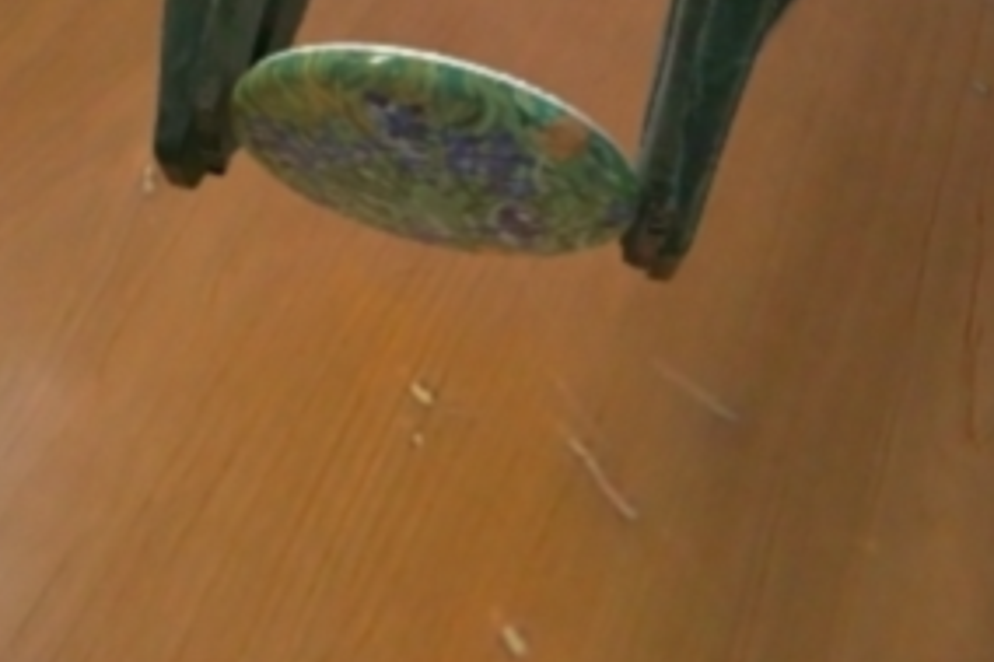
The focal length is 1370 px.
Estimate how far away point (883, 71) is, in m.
0.360
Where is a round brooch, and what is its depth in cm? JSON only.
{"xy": [519, 141], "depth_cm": 12.7}
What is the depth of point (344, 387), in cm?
28.3
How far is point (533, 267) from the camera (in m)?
0.307
